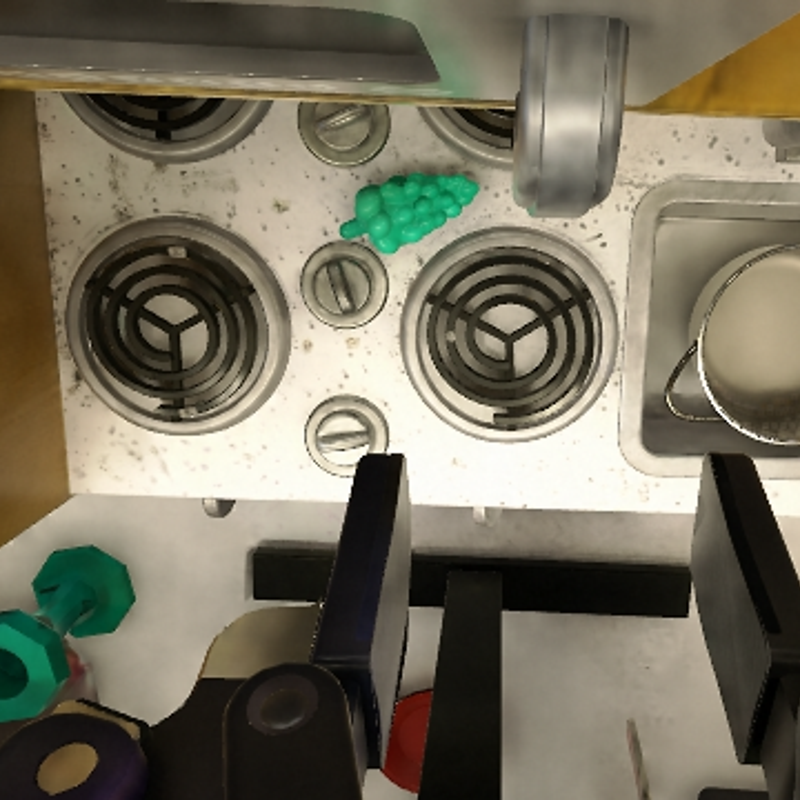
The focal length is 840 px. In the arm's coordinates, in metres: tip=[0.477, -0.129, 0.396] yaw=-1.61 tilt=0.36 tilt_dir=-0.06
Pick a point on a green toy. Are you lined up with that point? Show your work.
Green toy: pixel (436, 201)
Where the gripper would land: (514, 269)
Error right in the picture ≈ -0.045 m
Error up in the picture ≈ 0.040 m
Picture right, in the arm's axes = (cos(yaw), sin(yaw)) = (cos(-1.61), sin(-1.61)) = (-0.039, -0.999)
Picture up, in the arm's axes = (-sin(yaw), cos(yaw)) = (0.999, -0.039)
Move = error right × picture right + error up × picture up = -0.045 × (-0.039, -0.999) + 0.040 × (0.999, -0.039) = (0.042, 0.043) m
Goal = tip + move = (0.477, -0.129) + (0.042, 0.043) = (0.519, -0.086) m
Distance to move = √(0.042² + 0.043²) = 0.060 m
Lined up (within 0.02 m)? 0.060 ≥ 0.02, so no
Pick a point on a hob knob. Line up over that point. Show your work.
Hob knob: pixel (350, 436)
Where the gripper would land: (514, 269)
Error right in the picture ≈ -0.101 m
Error up in the picture ≈ -0.101 m
Picture right, in the arm's axes = (cos(yaw), sin(yaw)) = (cos(-1.61), sin(-1.61)) = (-0.039, -0.999)
Picture up, in the arm's axes = (-sin(yaw), cos(yaw)) = (0.999, -0.039)
Move = error right × picture right + error up × picture up = -0.101 × (-0.039, -0.999) + (-0.101) × (0.999, -0.039) = (-0.097, 0.105) m
Goal = tip + move = (0.477, -0.129) + (-0.097, 0.105) = (0.380, -0.024) m
Distance to move = √((-0.097)² + 0.105²) = 0.143 m
Lined up before moving (within 0.02 m)? 0.143 ≥ 0.02, so no
